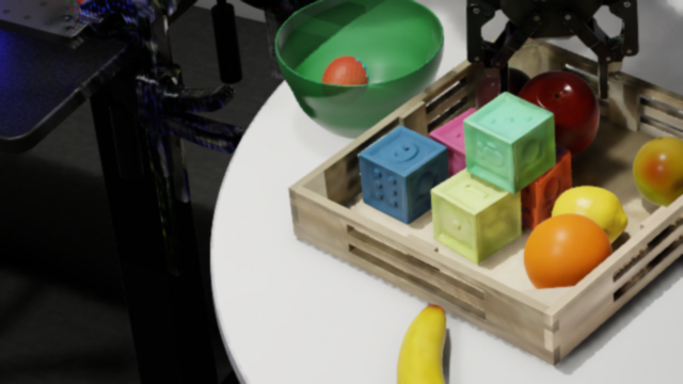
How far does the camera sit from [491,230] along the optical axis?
1.85 m

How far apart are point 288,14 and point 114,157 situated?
245 mm

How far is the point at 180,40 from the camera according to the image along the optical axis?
356.3 centimetres

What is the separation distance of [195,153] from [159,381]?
80.4 centimetres

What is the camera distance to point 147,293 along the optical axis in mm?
2473

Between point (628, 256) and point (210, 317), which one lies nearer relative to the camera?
point (628, 256)

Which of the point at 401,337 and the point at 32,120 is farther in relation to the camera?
the point at 32,120

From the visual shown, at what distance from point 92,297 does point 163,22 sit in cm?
102.3

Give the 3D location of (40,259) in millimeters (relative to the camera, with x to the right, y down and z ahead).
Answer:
(-422, 95, 3139)

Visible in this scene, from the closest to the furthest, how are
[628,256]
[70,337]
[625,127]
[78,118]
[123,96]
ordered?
1. [628,256]
2. [625,127]
3. [123,96]
4. [70,337]
5. [78,118]

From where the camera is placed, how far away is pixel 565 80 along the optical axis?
194.0 centimetres

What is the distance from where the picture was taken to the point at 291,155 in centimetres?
201.6

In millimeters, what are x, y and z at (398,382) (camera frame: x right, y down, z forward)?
(44, 147, 1723)

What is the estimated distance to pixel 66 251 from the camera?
3.15 m

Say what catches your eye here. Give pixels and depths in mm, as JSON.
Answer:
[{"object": "blue cube", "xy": [402, 160], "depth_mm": 1900}, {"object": "light green cube", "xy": [458, 202], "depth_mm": 1844}, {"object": "banana", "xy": [416, 364], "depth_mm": 1722}]

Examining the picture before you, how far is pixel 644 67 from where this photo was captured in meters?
2.08

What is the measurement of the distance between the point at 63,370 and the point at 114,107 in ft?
2.72

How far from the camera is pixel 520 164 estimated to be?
1.84 m
